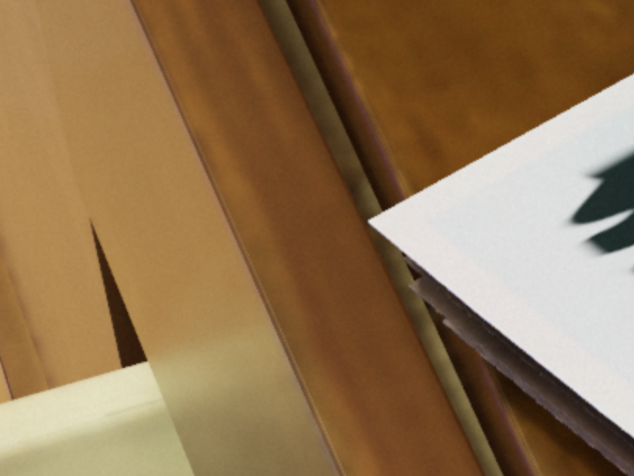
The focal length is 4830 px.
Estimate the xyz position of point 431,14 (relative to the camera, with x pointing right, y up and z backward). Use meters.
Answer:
(0.014, 0.028, -0.606)

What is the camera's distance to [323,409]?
0.571m

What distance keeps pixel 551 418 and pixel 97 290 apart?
0.332 meters

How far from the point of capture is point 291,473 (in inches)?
24.04

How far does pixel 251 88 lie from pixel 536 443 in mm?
92

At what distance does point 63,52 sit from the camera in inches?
29.66

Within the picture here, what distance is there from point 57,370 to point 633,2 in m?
0.465

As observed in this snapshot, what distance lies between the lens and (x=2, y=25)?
92.3 centimetres

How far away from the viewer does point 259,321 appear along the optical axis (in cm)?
59.8

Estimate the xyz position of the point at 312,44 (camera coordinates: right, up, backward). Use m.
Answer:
(-0.001, 0.025, -0.626)

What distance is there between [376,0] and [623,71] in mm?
36

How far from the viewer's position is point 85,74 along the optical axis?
72.8 centimetres

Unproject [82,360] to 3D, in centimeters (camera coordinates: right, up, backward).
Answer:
(-4.7, -2.5, -96.5)

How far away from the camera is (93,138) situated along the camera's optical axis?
0.746 meters

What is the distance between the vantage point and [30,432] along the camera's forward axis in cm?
78.7

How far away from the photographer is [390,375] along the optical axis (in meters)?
0.574

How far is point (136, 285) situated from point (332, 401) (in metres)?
0.176

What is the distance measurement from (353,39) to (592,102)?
0.056 m
